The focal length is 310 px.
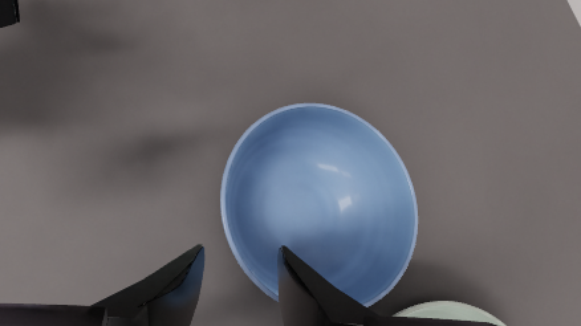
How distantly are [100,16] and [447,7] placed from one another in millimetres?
365

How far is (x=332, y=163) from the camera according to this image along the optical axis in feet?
0.829

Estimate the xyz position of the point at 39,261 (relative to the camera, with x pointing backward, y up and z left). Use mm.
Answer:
(-172, -64, 162)

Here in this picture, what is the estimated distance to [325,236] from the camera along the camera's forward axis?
9.57 inches

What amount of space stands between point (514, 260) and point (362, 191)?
7.19 inches

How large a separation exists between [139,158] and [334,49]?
0.207 m

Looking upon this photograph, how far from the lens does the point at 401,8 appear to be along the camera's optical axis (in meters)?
0.359

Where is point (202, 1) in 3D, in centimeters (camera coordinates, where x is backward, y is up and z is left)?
(-27.1, 14.0, 8.2)

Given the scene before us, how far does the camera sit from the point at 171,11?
257mm

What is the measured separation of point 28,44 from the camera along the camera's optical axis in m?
0.207

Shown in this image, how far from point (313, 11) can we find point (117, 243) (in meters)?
0.272

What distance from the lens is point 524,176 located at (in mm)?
353

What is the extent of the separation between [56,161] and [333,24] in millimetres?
271

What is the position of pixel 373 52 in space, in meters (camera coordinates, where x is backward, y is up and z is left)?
(-0.326, 0.108, -0.077)

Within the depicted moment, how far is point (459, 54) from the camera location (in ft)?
1.217

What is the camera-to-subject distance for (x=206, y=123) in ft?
0.787

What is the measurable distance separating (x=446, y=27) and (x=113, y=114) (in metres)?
0.360

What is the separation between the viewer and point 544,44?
0.433 meters
